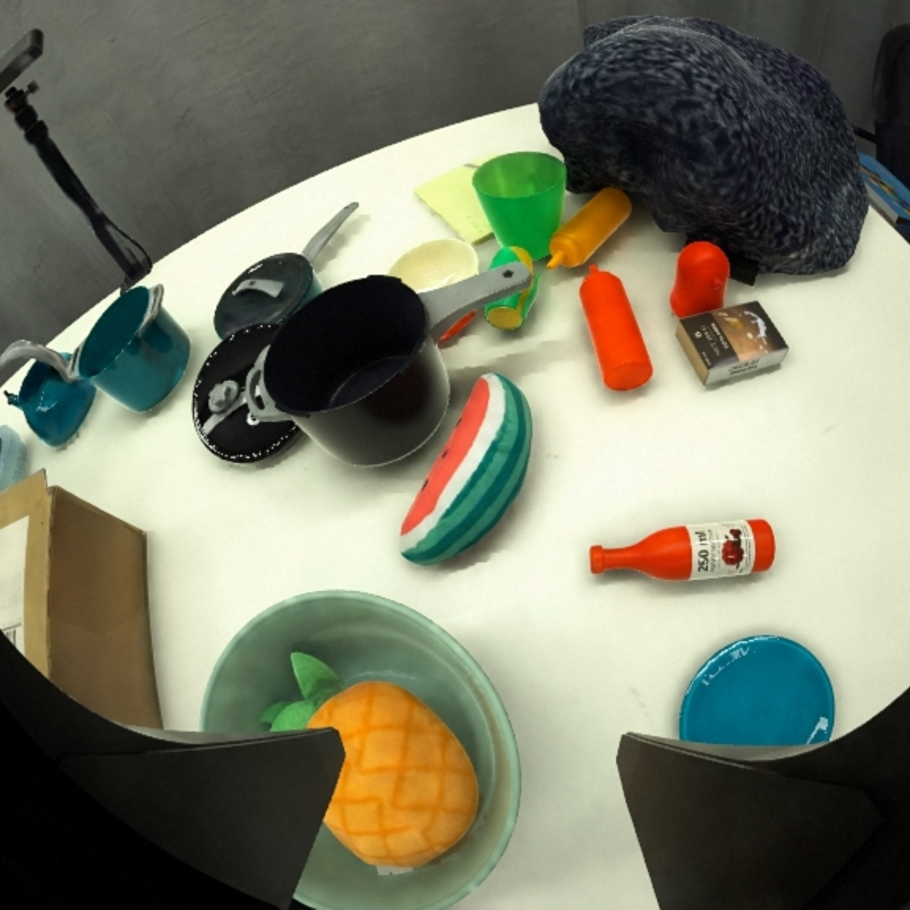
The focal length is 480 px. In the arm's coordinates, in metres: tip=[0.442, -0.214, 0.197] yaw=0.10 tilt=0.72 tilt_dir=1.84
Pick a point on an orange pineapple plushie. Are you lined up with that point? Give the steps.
Orange pineapple plushie: at (381, 790)
Spot straight below the gripper: (532, 704)
Error right in the picture: about -0.056 m
Error up in the picture: about -0.035 m
Picture right, in the arm's axes = (cos(yaw), sin(yaw)) = (cos(0.10), sin(0.10)) = (0.995, 0.100)
Picture up, in the arm's axes = (-sin(yaw), cos(yaw)) = (-0.100, 0.995)
Move = error right * picture right + error up * picture up = -0.056 * (0.995, 0.100) + (-0.035) * (-0.100, 0.995) = (-0.052, -0.040) m
New position = tip + move = (0.442, -0.214) + (-0.052, -0.040) = (0.390, -0.254) m
Distance to move = sqrt((-0.052)^2 + (-0.040)^2) = 0.066 m
Lined up (within 0.02 m)? 0.066 >= 0.02, so no
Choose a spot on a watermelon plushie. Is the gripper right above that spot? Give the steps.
Watermelon plushie: at (446, 501)
Spot straight below the gripper: (532, 704)
Error right in the picture: about -0.043 m
Error up in the picture: about 0.114 m
Picture right, in the arm's axes = (cos(yaw), sin(yaw)) = (cos(0.10), sin(0.10)) = (0.995, 0.100)
Picture up, in the arm's axes = (-sin(yaw), cos(yaw)) = (-0.100, 0.995)
Move = error right * picture right + error up * picture up = -0.043 * (0.995, 0.100) + 0.114 * (-0.100, 0.995) = (-0.054, 0.109) m
New position = tip + move = (0.442, -0.214) + (-0.054, 0.109) = (0.388, -0.105) m
Distance to move = sqrt((-0.054)^2 + 0.109^2) = 0.122 m
Lined up (within 0.02 m)? 0.122 >= 0.02, so no
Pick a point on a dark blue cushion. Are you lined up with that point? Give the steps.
Dark blue cushion: at (664, 84)
Spot straight below the gripper: (532, 704)
Error right in the picture: about 0.117 m
Error up in the picture: about 0.351 m
Picture right, in the arm's axes = (cos(yaw), sin(yaw)) = (cos(0.10), sin(0.10)) = (0.995, 0.100)
Picture up, in the arm's axes = (-sin(yaw), cos(yaw)) = (-0.100, 0.995)
Move = error right * picture right + error up * picture up = 0.117 * (0.995, 0.100) + 0.351 * (-0.100, 0.995) = (0.081, 0.361) m
New position = tip + move = (0.442, -0.214) + (0.081, 0.361) = (0.523, 0.147) m
Distance to move = sqrt(0.081^2 + 0.361^2) = 0.370 m
Lined up (within 0.02 m)? 0.370 >= 0.02, so no
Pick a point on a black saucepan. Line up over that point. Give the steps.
Black saucepan: at (343, 360)
Spot straight below the gripper: (532, 704)
Error right in the picture: about -0.144 m
Error up in the picture: about 0.248 m
Picture right, in the arm's axes = (cos(yaw), sin(yaw)) = (cos(0.10), sin(0.10)) = (0.995, 0.100)
Picture up, in the arm's axes = (-sin(yaw), cos(yaw)) = (-0.100, 0.995)
Move = error right * picture right + error up * picture up = -0.144 * (0.995, 0.100) + 0.248 * (-0.100, 0.995) = (-0.168, 0.232) m
New position = tip + move = (0.442, -0.214) + (-0.168, 0.232) = (0.274, 0.018) m
Distance to move = sqrt((-0.168)^2 + 0.232^2) = 0.286 m
Lined up already (within 0.02 m)? 0.286 >= 0.02, so no
